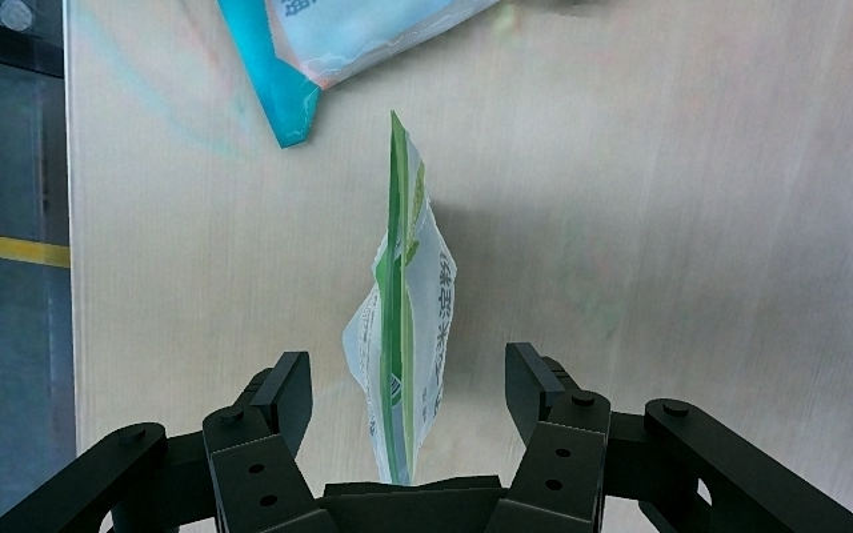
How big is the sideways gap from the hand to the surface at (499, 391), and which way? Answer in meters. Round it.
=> Right by 0.06 m.
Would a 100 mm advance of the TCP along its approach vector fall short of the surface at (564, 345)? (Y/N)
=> Y.
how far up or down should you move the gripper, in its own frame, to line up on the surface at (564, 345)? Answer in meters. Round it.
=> Down by 0.05 m.
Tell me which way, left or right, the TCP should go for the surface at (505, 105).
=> Right.
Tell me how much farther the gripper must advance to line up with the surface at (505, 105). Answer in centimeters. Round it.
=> 16 cm.
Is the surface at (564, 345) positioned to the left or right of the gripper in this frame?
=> Right.
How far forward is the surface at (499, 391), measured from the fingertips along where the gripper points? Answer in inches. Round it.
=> 6 in.
